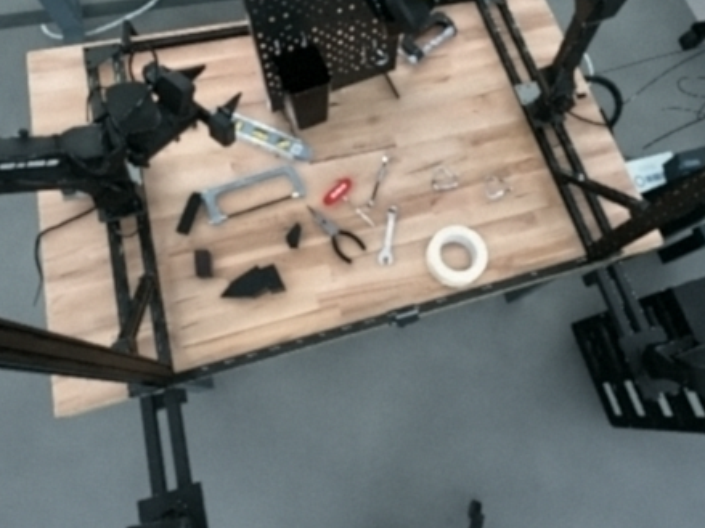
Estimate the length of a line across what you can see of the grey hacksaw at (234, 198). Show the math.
Physical span ≈ 24.5 cm
Edge pixels: (179, 217), (298, 177)
Apparent span = √((298 - 179)² + (217 - 177)²) = 126 px
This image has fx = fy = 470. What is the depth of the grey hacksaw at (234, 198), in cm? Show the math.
Depth = focal length × physical span / apparent span = 470 × 24.5 / 126 = 91.4 cm
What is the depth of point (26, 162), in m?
0.700
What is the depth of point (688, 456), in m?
1.645
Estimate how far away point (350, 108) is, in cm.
108.4
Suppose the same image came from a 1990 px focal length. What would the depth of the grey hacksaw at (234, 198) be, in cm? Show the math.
Depth = focal length × physical span / apparent span = 1990 × 24.5 / 126 = 386.9 cm
